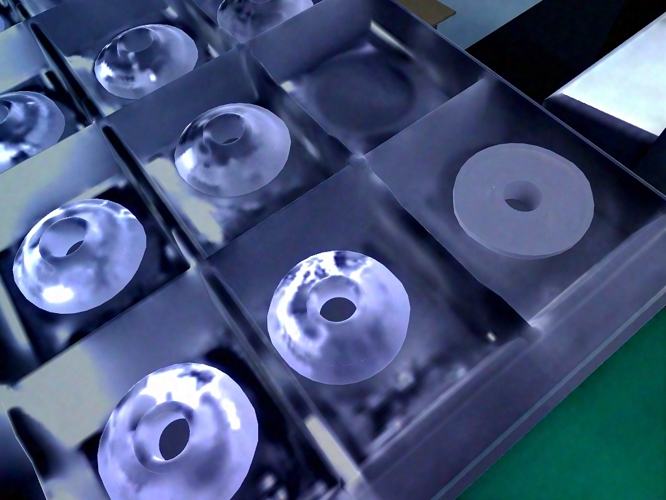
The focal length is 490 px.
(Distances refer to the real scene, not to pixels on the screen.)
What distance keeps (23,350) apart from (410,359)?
106mm

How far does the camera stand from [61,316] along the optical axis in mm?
141

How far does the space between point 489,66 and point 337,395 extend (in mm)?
954

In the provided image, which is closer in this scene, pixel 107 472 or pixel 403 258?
pixel 107 472

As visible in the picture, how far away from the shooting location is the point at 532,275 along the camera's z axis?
138mm

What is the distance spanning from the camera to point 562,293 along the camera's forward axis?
5.27 inches

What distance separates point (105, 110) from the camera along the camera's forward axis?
0.590 ft

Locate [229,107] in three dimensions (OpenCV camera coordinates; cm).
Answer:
(-3.5, -4.9, 16.8)

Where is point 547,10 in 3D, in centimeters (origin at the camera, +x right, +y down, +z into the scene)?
(44.1, -49.2, 100.3)

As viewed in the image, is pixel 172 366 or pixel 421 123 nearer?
pixel 172 366

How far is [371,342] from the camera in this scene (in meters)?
0.124

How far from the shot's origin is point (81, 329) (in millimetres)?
139

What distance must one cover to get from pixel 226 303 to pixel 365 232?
48 millimetres

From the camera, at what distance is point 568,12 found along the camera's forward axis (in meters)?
0.996

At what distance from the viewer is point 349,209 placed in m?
0.152

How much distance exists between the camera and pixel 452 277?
131mm

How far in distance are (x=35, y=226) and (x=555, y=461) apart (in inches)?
6.69

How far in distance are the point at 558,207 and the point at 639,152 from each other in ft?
0.305

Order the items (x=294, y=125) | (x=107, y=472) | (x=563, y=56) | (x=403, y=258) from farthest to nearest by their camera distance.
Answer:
(x=563, y=56), (x=294, y=125), (x=403, y=258), (x=107, y=472)

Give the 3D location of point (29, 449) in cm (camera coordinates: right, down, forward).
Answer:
(-7.0, 4.6, 11.2)

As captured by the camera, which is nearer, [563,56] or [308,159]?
[308,159]

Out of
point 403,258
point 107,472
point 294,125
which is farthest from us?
point 294,125

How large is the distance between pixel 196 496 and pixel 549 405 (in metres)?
0.091
